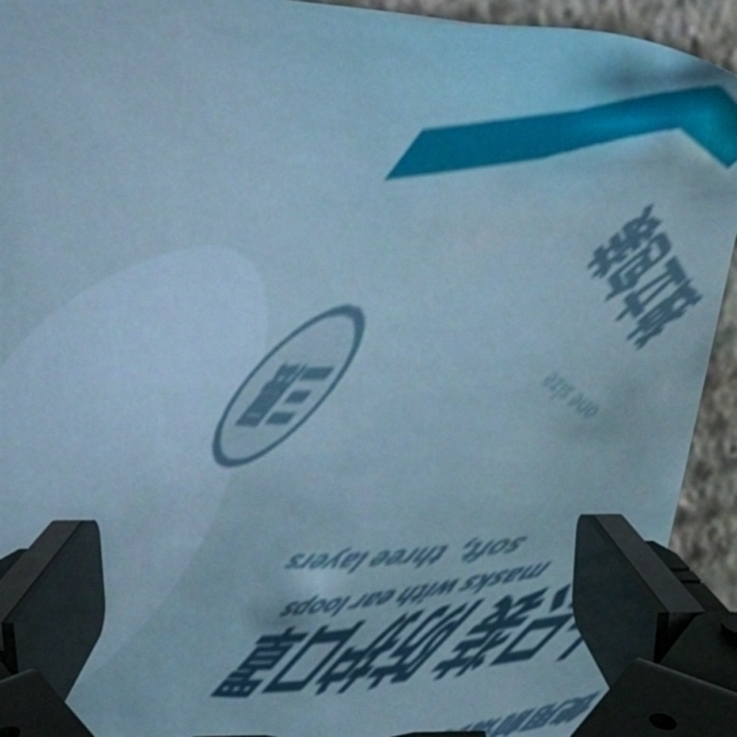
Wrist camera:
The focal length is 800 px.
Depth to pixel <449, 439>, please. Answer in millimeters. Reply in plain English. The z-distance from the camera to pixel <449, 439> is 190mm.
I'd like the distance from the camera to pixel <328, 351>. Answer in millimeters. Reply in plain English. Pixel <328, 351> has a depth from the camera of 181mm.
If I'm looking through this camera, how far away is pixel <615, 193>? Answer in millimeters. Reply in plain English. Looking through the camera, pixel <615, 193> is about 183mm away.
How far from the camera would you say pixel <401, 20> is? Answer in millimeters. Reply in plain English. The camera is separated from pixel <401, 20> by 175mm.
